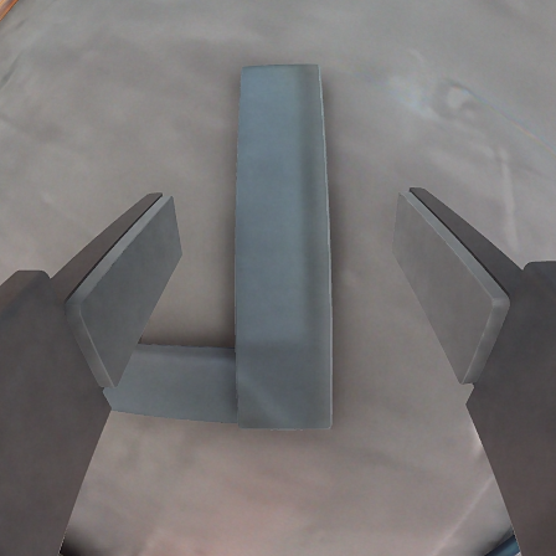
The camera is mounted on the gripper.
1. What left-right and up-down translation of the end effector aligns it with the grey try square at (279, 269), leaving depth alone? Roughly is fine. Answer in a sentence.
Centering the claw on the grey try square means moving it 0 cm left and 2 cm down.
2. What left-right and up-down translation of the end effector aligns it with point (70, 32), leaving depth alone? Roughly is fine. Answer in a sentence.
Centering the claw on point (70, 32) means moving it 13 cm left and 8 cm up.
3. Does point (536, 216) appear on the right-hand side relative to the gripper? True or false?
true
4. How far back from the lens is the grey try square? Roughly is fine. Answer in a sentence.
Relative to the camera, the grey try square sits at a depth of 11 cm.
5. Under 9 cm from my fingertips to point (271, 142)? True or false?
true
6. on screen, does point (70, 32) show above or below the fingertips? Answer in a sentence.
Point (70, 32) appears above the fingertips in the picture.
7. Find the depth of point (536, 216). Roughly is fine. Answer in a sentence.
The z-distance from the camera to point (536, 216) is 12 cm.
